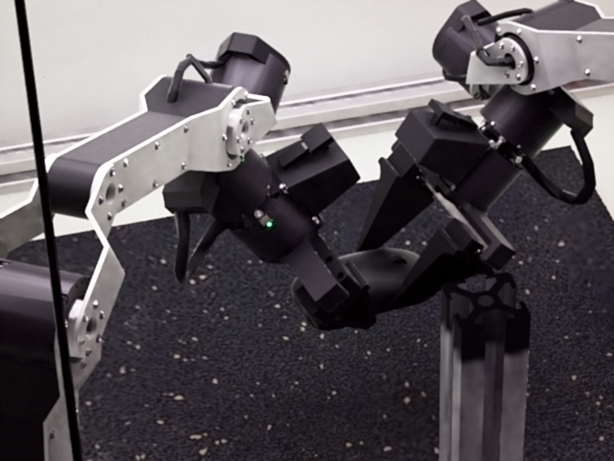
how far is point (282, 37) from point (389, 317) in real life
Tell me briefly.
A string stretched from point (389, 317) to point (282, 37) would measure 0.3 meters.
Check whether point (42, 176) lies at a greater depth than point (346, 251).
no
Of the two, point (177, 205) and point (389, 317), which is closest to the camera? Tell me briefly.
Between point (177, 205) and point (389, 317), the lens is nearest to point (177, 205).
